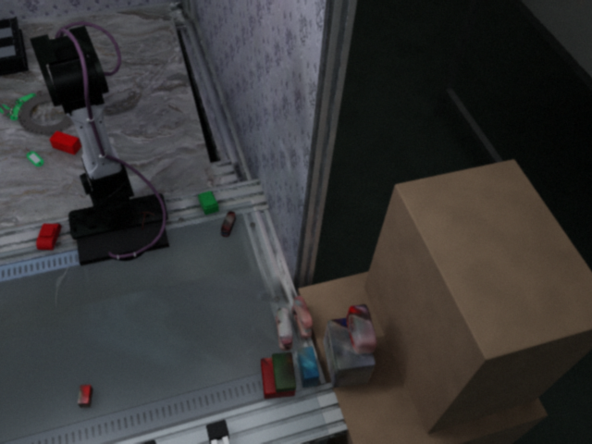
- Depth to the red block located at (48,242), please. Measure in mm. Return JSON.
- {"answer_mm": 1210}
- Depth to the point at (443,413), please. Measure in mm. Return JSON.
- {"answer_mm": 955}
- Depth to the point at (419,237), please. Measure in mm. Return JSON.
- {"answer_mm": 900}
